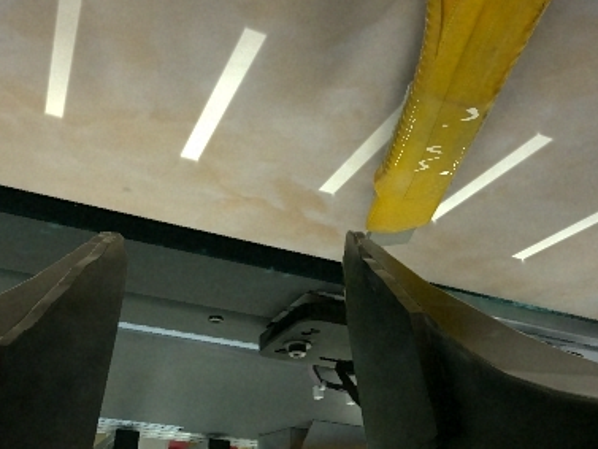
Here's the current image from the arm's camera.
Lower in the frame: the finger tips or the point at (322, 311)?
the point at (322, 311)
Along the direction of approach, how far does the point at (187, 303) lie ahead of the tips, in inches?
around 2 inches
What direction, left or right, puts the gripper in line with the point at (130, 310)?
left
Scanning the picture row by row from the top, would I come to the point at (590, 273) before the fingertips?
no
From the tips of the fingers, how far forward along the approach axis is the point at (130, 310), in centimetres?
around 6 centimetres
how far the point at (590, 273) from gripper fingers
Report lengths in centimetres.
around 21 centimetres
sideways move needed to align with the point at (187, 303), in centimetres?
left by 3 centimetres
